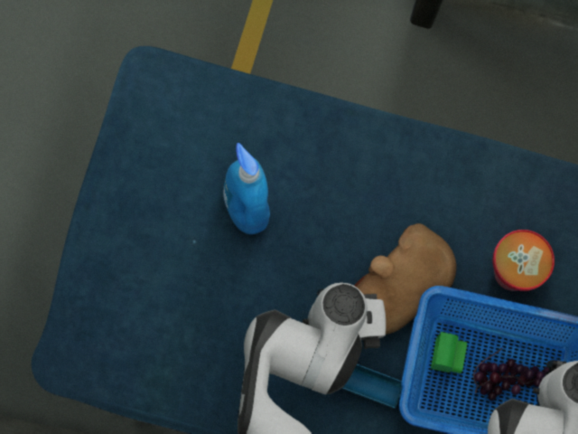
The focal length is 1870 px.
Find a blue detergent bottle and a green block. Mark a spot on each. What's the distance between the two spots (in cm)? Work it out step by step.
Blue detergent bottle: at (255, 208), depth ≈ 346.3 cm
Green block: at (448, 351), depth ≈ 352.7 cm
Gap across the image ≈ 45.2 cm
Depth gap = 352.7 - 346.3 = 6.4 cm
Distance = √(gap across the image² + depth gap²) = √(45.2² + 6.4²) = 45.7 cm
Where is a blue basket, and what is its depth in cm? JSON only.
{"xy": [436, 420], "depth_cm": 348.0}
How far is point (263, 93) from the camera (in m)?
3.693
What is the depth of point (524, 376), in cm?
357.7
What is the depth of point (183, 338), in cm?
357.0
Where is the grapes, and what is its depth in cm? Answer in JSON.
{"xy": [480, 376], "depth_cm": 355.0}
